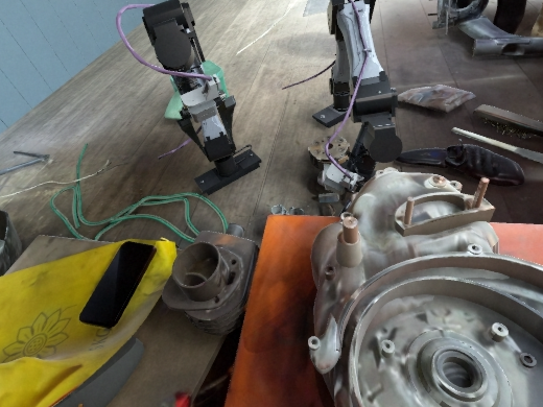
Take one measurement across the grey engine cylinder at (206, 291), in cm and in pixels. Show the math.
Real size ≈ 15.1 cm
Opposite edges: (197, 328), (221, 232)
Size in the image = √((221 − 197)² + (328 − 232)²) = 99 px
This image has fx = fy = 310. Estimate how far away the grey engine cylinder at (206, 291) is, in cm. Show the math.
Distance = focal length × real size / size in the image = 310 × 15.1 / 99 = 47.3 cm
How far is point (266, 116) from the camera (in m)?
1.191
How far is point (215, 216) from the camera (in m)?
0.878
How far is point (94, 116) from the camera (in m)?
1.596
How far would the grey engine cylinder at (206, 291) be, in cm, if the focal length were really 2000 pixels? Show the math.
Distance = focal length × real size / size in the image = 2000 × 15.1 / 99 = 305.1 cm
